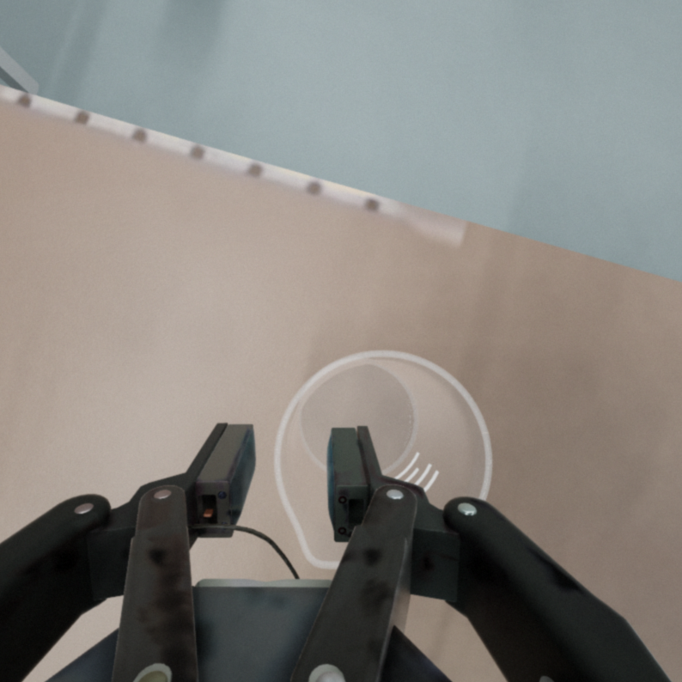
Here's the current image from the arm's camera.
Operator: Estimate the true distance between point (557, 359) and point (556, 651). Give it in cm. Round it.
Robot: roughly 21 cm
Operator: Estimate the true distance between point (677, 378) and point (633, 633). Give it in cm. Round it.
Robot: roughly 25 cm
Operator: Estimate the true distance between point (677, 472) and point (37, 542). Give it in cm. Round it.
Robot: roughly 33 cm
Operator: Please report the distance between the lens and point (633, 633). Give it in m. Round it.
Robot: roughly 0.07 m
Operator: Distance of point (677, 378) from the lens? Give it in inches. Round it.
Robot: roughly 10 in
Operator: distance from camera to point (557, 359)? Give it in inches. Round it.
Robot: roughly 10 in
